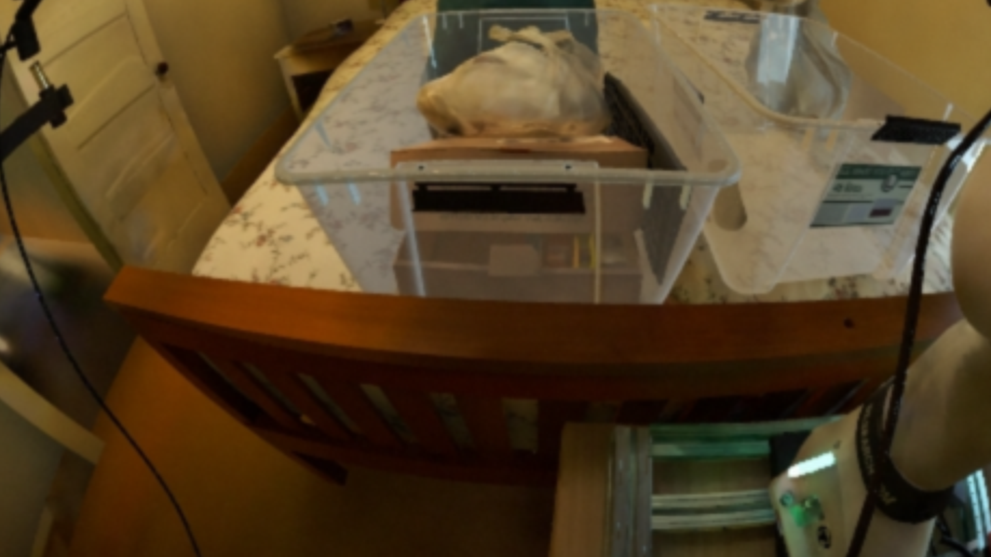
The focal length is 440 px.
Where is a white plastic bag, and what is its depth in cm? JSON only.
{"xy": [564, 89], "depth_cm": 60.9}
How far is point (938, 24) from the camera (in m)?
0.68
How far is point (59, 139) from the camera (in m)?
0.87
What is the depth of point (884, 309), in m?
0.36
